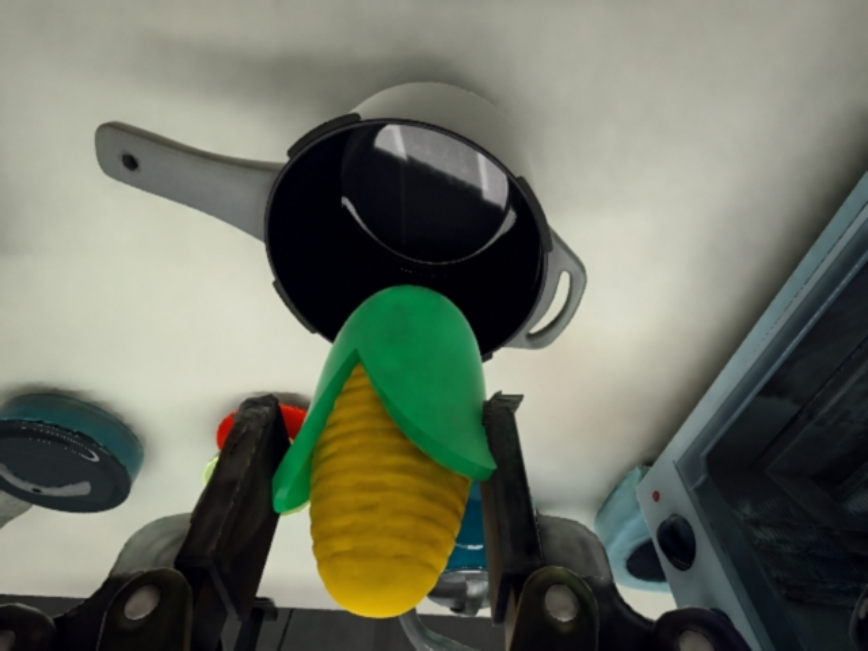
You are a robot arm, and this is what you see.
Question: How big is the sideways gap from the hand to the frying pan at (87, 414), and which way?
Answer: 24.5 cm left.

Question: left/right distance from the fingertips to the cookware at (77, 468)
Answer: 25.1 cm left.

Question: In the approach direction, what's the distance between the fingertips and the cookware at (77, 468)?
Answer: 13.9 cm.

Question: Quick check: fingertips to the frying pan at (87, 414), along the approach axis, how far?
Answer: 16.4 cm.

